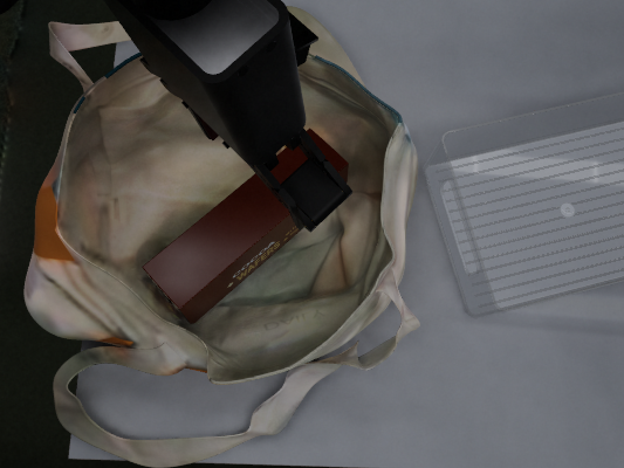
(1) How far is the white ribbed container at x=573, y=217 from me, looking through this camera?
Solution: 613 millimeters
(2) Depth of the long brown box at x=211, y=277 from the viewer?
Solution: 502 millimeters
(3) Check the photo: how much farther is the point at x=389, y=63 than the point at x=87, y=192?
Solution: 112 millimeters
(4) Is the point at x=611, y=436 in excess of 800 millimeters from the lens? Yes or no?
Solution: No
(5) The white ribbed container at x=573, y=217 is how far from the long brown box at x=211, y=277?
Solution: 344 millimeters
